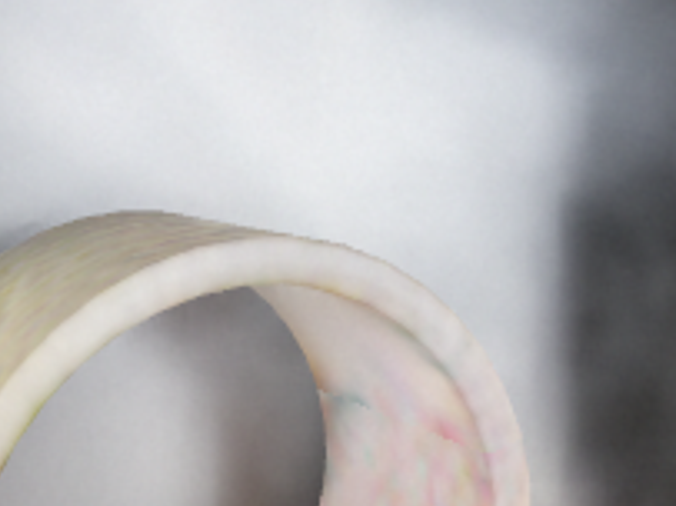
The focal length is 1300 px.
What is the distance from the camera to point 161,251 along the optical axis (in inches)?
6.40

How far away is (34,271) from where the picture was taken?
177 mm

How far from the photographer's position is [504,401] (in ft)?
0.605

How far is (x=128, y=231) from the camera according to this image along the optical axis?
0.591ft

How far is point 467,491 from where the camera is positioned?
0.629 ft

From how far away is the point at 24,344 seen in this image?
0.506ft

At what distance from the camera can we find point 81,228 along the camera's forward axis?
19.2cm

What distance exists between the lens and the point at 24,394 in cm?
15.1
